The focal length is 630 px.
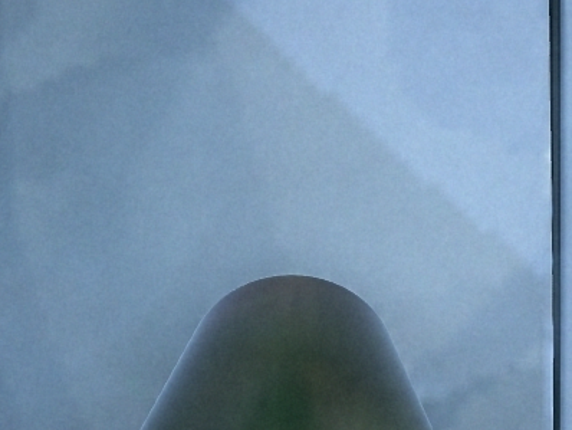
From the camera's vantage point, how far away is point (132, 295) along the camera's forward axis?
214mm

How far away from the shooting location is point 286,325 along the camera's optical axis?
0.133 m

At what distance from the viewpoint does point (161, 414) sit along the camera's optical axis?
0.115 meters

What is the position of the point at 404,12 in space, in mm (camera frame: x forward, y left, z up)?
(185, -35, 59)

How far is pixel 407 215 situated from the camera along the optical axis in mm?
206

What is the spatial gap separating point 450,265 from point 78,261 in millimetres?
125

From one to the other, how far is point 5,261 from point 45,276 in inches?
0.53

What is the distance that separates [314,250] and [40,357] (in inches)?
4.09

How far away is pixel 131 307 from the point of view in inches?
8.49

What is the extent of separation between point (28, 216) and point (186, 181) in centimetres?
5.2

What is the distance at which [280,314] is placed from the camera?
0.139 metres

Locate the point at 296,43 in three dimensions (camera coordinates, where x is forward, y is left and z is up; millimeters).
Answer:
(187, -3, 50)

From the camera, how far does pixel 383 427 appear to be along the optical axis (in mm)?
101

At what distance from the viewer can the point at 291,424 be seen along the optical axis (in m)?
0.096

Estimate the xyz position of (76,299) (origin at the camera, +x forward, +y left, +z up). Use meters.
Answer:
(0.215, 0.071, -0.029)

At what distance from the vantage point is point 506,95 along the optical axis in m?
0.194

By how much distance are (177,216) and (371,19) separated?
0.086 meters

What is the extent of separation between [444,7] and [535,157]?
0.057 metres
